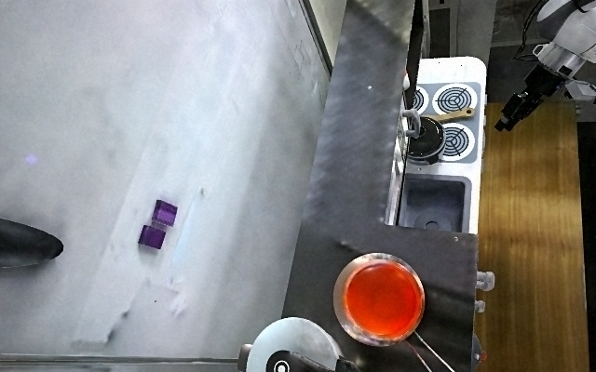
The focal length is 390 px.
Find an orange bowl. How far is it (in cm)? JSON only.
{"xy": [395, 296], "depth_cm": 60.0}
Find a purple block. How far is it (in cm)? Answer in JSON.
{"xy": [168, 211], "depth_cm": 69.7}
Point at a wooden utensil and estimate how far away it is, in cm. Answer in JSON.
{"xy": [442, 119], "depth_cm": 108.6}
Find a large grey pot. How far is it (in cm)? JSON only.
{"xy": [242, 357], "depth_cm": 56.6}
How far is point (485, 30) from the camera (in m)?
1.414
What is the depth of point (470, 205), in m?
0.978
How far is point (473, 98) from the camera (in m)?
1.091
